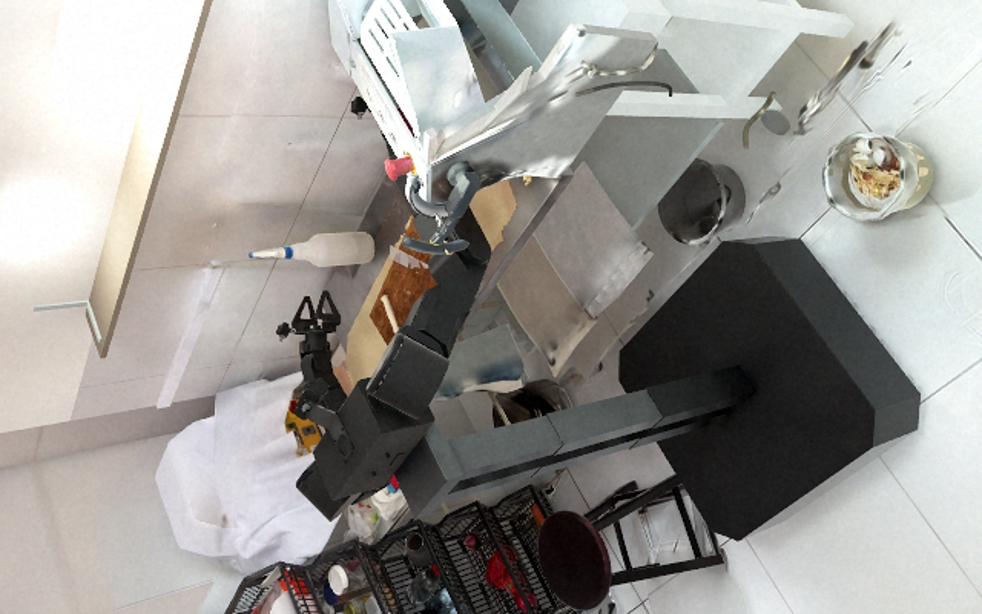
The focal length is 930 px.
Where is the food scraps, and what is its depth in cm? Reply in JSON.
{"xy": [863, 152], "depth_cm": 208.2}
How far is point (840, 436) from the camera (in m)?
2.129
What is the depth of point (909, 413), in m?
2.160
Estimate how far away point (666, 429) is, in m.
2.197
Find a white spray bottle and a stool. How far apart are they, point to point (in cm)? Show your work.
White spray bottle: at (333, 255), depth ≈ 237.5 cm
Stool: at (582, 570), depth ≈ 253.5 cm
Offset in the image plane ≈ 107.2 cm
Depth offset = 253.5 - 237.5 = 16.0 cm
Straight-line distance = sqrt(offset in the image plane^2 + depth offset^2) = sqrt(107.2^2 + 16.0^2) = 108.4 cm
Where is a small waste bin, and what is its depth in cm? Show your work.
Pixel: (866, 194)
Opposite edges: (822, 175), (932, 175)
Span in the image = 932 - 822 = 110 px
Actual span ≈ 24.2 cm
Distance from the camera = focal length * actual span / span in the image = 930 * 24.2 / 110 = 204.6 cm
